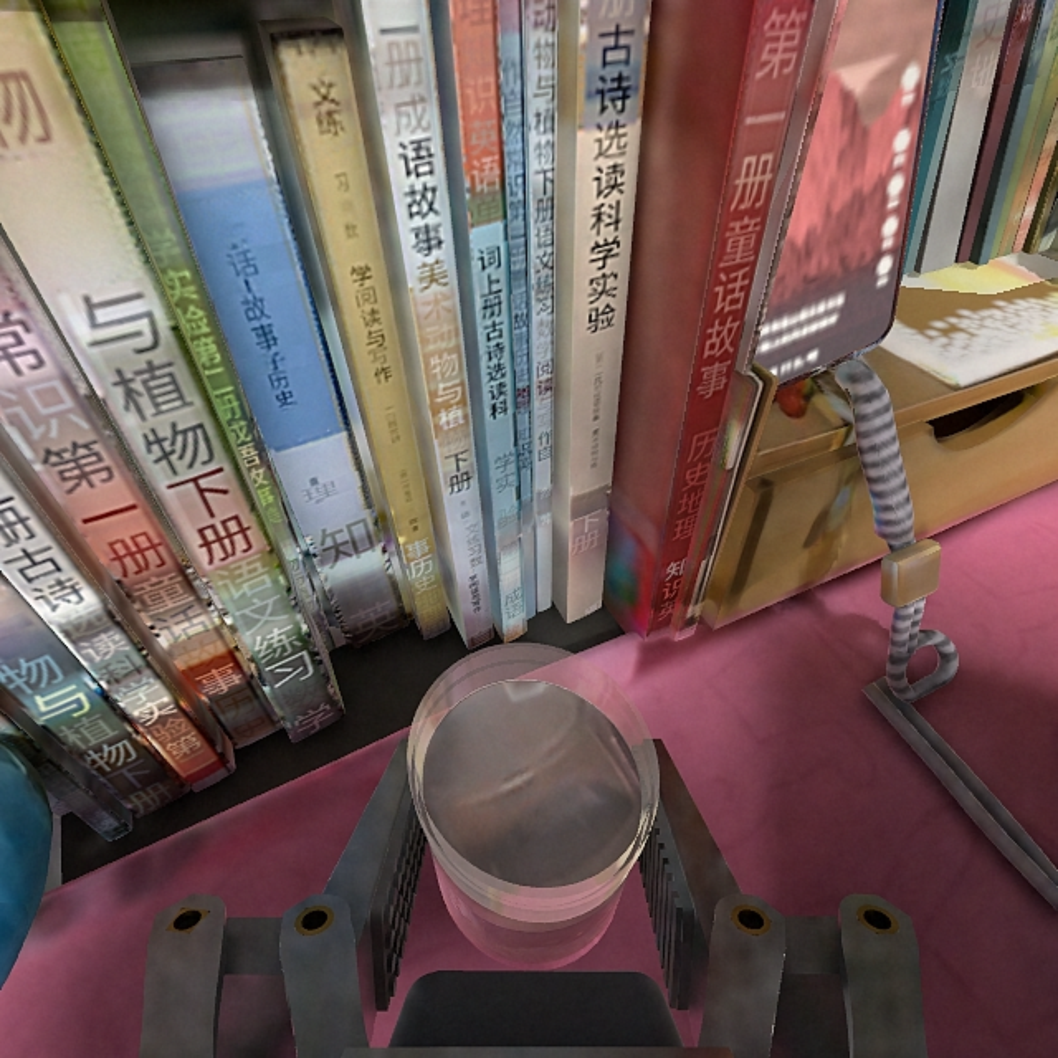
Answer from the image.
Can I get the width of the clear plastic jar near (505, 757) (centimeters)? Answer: 4.9
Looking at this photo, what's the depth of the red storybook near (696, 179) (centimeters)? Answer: 15.4
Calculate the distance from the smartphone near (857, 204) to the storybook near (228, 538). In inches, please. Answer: 8.6
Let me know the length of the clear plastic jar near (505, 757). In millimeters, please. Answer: 76
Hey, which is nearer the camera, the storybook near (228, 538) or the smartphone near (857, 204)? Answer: storybook
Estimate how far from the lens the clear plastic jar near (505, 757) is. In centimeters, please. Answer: 15.4
